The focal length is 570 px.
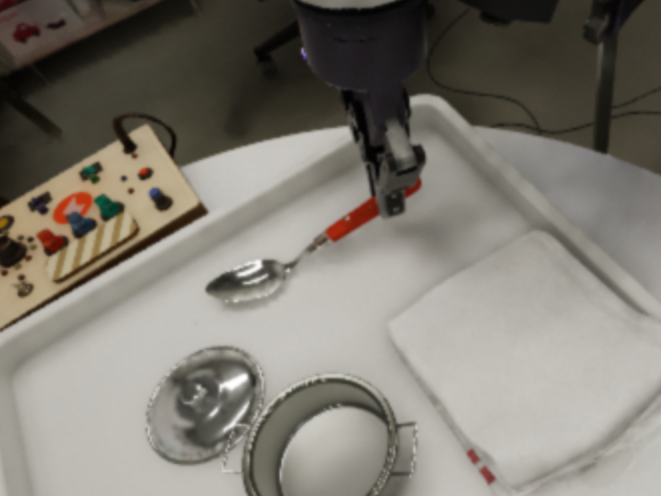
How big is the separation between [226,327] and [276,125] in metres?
1.464

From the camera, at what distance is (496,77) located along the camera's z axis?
5.531ft

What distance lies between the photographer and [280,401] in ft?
1.235

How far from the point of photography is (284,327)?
460mm

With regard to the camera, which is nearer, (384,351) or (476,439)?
(476,439)

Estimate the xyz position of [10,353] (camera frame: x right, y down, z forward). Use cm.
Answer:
(-25.3, 8.9, 52.2)

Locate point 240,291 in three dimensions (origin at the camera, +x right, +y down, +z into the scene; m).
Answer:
(-0.069, 0.037, 0.490)

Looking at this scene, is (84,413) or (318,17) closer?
(318,17)

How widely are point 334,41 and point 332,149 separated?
0.195m

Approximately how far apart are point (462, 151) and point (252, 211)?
7.54 inches

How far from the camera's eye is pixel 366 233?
1.612 feet

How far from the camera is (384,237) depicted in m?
0.482

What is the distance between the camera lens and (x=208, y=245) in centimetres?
53.2

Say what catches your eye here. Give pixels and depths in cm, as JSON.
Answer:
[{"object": "small silver lid", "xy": [180, 435], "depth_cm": 42.2}, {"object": "red-handled utensil", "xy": [246, 285], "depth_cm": 49.5}, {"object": "white folded cloth", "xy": [540, 315], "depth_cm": 36.9}, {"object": "silver pot", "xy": [326, 443], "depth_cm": 38.6}]

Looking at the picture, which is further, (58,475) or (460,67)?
(460,67)

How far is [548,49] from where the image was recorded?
5.531 ft

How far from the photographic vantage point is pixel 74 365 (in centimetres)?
51.2

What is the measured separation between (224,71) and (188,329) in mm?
1793
